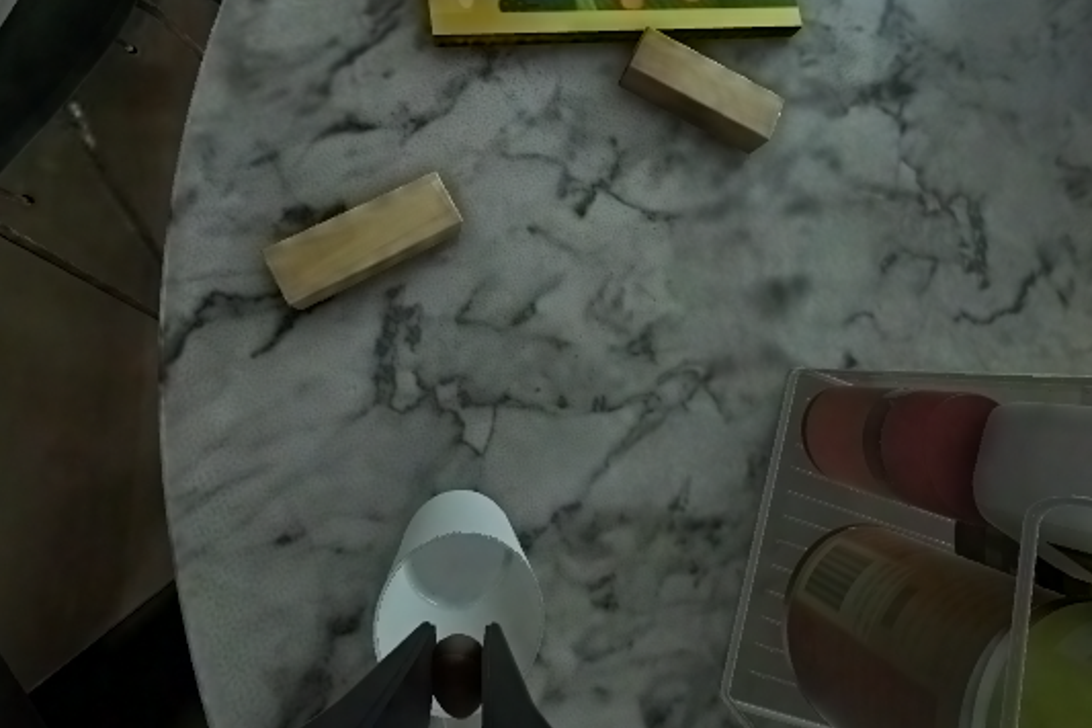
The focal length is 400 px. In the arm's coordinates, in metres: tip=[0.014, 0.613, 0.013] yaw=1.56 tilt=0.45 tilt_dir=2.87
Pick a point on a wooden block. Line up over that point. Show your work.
Wooden block: pixel (707, 103)
Where the gripper would land: (454, 508)
Gap right in the image ≈ 0.114 m
Gap up in the image ≈ 0.179 m
Image right, in the arm's axes = (cos(yaw), sin(yaw)) = (cos(1.56), sin(1.56)) = (0.011, 1.000)
Image up, in the arm's axes = (-sin(yaw), cos(yaw)) = (-1.000, 0.011)
Move = gap right × image right + gap up × image up = 0.114 × (0.011, 1.000) + 0.179 × (-1.000, 0.011) = (-0.178, 0.116) m
Target = tip + move = (0.014, 0.613) + (-0.178, 0.116) = (-0.164, 0.729) m
Length of the move = √((-0.178)² + 0.116²) = 0.212 m
Lined up already (within 0.02 m)? 0.212 ≥ 0.02, so no
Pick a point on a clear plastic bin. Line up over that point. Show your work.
Clear plastic bin: pixel (888, 603)
Where the gripper would land: (454, 508)
Gap right in the image ≈ 0.130 m
Gap up in the image ≈ -0.014 m
Image right, in the arm's axes = (cos(yaw), sin(yaw)) = (cos(1.56), sin(1.56)) = (0.011, 1.000)
Image up, in the arm's axes = (-sin(yaw), cos(yaw)) = (-1.000, 0.011)
Move = gap right × image right + gap up × image up = 0.130 × (0.011, 1.000) + (-0.014) × (-1.000, 0.011) = (0.015, 0.130) m
Target = tip + move = (0.014, 0.613) + (0.015, 0.130) = (0.029, 0.743) m
Length of the move = √(0.015² + 0.130²) = 0.131 m
Lined up already (within 0.02 m)? 0.131 ≥ 0.02, so no
